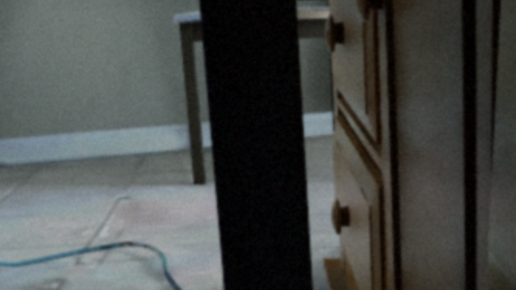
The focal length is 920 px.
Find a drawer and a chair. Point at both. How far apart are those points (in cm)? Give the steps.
Drawer: pixel (358, 227), depth ≈ 107.5 cm
Chair: pixel (191, 30), depth ≈ 249.0 cm
Gap in the image plane ≈ 76.4 cm
Depth gap = 249.0 − 107.5 = 141.5 cm
Straight-line distance = √(gap in the image plane² + depth gap²) = √(76.4² + 141.5²) = 160.8 cm
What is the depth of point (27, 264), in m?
1.883
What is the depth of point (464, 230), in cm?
52.7
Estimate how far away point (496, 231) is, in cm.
43.8
